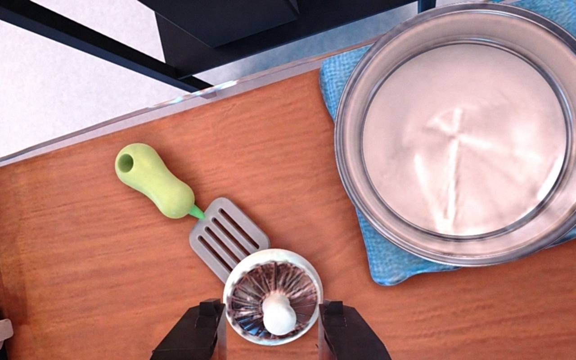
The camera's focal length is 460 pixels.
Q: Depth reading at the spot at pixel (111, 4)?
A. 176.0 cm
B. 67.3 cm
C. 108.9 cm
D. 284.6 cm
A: C.
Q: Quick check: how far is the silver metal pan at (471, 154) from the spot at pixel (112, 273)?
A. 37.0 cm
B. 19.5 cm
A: B.
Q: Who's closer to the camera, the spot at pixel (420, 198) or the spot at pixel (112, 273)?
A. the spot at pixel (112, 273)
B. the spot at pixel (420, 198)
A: B.
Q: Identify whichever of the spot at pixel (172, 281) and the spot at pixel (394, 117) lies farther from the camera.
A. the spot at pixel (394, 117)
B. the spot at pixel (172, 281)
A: B.
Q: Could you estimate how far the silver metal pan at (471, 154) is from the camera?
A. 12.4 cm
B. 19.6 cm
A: B.
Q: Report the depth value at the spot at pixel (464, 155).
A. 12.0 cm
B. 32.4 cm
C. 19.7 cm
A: C.
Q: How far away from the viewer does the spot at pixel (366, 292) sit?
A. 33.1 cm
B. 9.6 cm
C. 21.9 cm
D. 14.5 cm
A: C.
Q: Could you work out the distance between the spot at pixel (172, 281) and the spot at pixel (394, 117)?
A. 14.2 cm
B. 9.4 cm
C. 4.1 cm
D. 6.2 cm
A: A.
